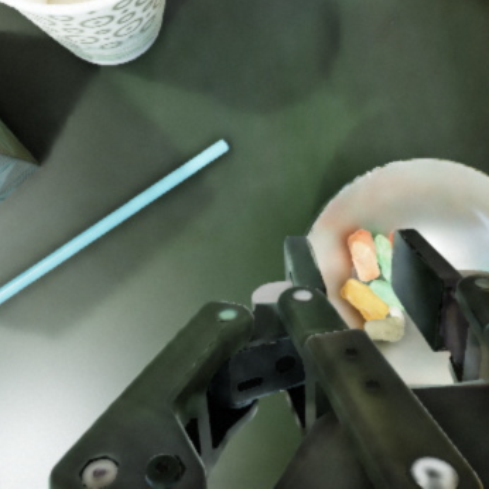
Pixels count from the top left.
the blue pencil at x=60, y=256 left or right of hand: left
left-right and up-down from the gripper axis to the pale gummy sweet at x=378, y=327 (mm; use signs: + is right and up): (+45, -81)
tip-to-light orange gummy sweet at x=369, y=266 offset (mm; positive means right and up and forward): (+43, -53, +107)
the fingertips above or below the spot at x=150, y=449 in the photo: above
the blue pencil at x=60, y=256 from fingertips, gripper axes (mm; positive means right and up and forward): (-129, -45, +100)
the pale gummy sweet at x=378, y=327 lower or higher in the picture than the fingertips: lower
